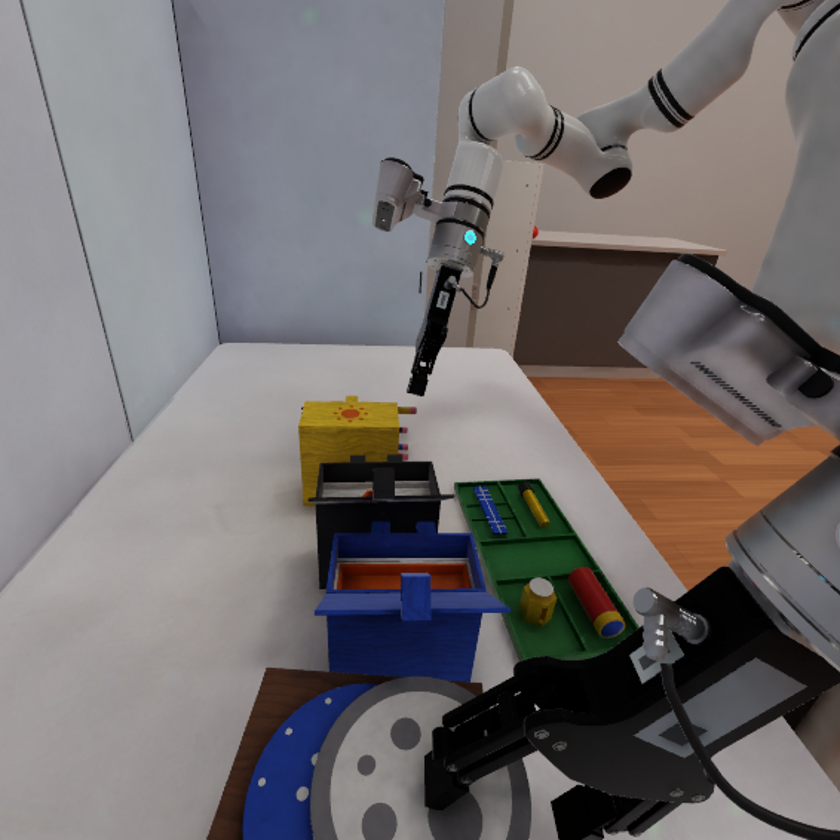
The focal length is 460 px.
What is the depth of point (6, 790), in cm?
26.9
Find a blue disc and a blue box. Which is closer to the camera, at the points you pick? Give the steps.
Blue disc: at (287, 779), depth: about 19.7 cm
Blue box: at (377, 603), depth: about 25.4 cm
Comparison: 19.7 < 25.4
Closer: blue disc
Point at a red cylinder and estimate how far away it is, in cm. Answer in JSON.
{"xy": [598, 616], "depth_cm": 37.8}
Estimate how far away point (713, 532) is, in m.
1.686
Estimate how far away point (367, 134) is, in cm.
82.4
